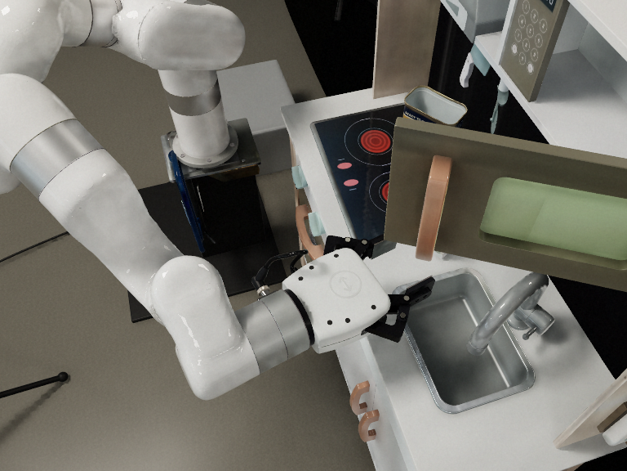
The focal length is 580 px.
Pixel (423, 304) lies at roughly 85.0 cm from the camera.
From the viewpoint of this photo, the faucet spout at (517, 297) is 63.7 cm away.
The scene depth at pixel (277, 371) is 126.9 cm.
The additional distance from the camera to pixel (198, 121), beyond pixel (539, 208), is 63.1 cm.
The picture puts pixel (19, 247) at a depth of 149.3 cm.
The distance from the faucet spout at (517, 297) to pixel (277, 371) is 73.8 cm.
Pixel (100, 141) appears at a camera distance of 171.1 cm.
